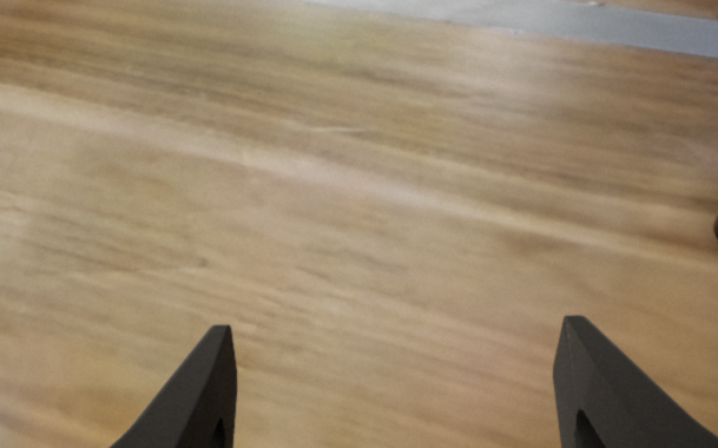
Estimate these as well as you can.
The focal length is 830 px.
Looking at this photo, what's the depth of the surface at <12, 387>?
10.7 inches.

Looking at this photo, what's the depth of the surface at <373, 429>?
9.7 inches.

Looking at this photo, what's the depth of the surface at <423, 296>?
10.5 inches.

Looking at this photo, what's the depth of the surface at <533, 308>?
10.2 inches.

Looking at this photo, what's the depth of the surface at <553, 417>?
9.5 inches.

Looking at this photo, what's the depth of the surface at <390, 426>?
9.7 inches.

